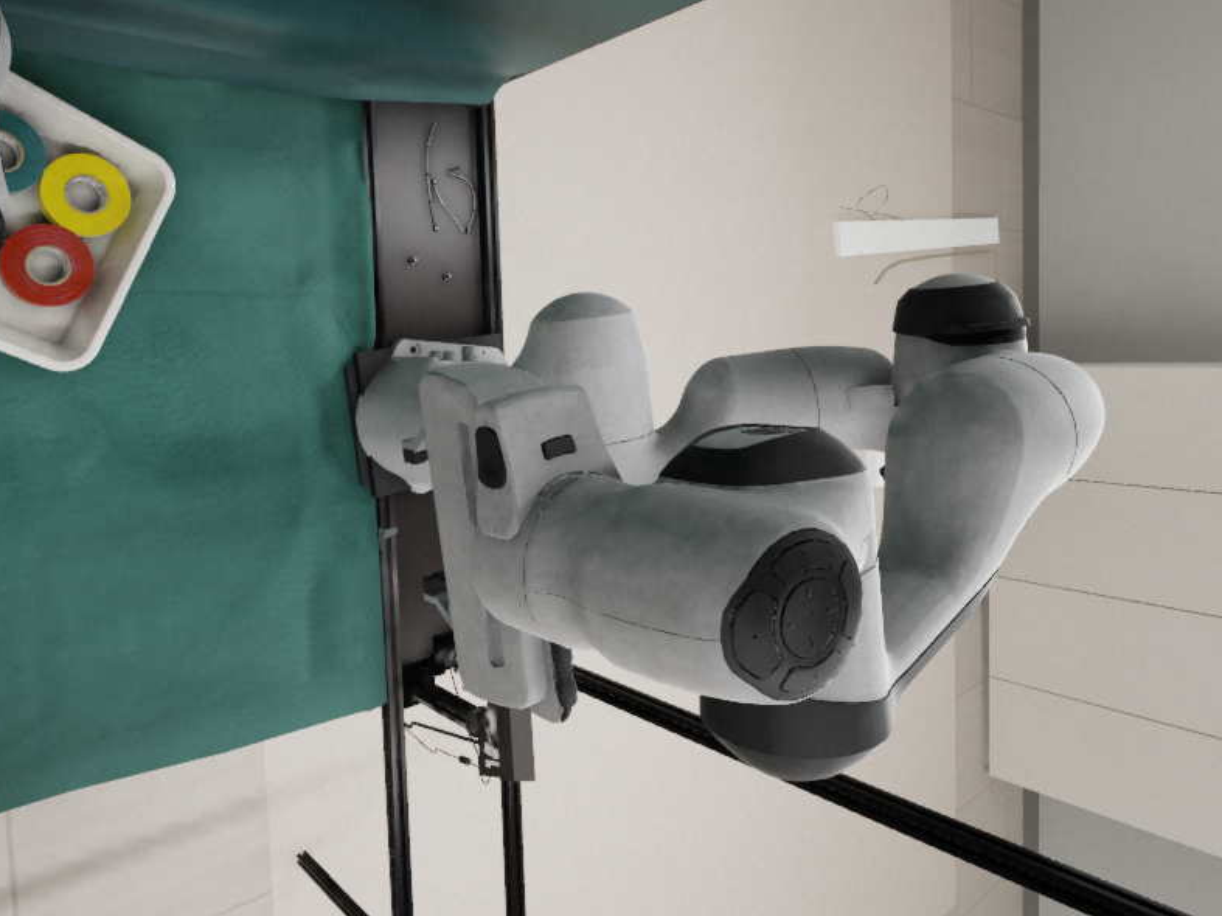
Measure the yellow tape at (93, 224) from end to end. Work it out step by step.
True span ≈ 7.6 cm
Edges: (66, 229), (102, 158)
Span in the image = √((102 - 66)² + (229 - 158)²) = 80 px
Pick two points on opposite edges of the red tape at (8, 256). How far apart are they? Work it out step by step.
True span ≈ 7.6 cm
Edges: (45, 223), (45, 307)
Span in the image = 307 - 223 = 84 px
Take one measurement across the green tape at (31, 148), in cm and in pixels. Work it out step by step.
True span ≈ 6.3 cm
Edges: (17, 116), (29, 187)
Span in the image = √((29 - 17)² + (187 - 116)²) = 72 px
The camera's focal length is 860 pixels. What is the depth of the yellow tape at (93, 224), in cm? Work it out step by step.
Distance from the camera = focal length · true span / span in the image = 860 · 7.6 / 80 = 81.7 cm
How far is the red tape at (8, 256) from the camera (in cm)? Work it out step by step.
Distance from the camera = focal length · true span / span in the image = 860 · 7.6 / 84 = 77.8 cm
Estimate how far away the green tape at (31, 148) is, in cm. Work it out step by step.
Distance from the camera = focal length · true span / span in the image = 860 · 6.3 / 72 = 75.2 cm
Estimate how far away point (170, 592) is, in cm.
87.5
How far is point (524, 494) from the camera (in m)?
0.420
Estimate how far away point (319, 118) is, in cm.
96.5
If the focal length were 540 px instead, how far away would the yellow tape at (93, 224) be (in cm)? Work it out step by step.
Distance from the camera = focal length · true span / span in the image = 540 · 7.6 / 80 = 51.3 cm
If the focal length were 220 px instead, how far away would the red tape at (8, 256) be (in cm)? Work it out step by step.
Distance from the camera = focal length · true span / span in the image = 220 · 7.6 / 84 = 19.9 cm
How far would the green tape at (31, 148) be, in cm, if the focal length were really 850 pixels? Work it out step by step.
Distance from the camera = focal length · true span / span in the image = 850 · 6.3 / 72 = 74.4 cm
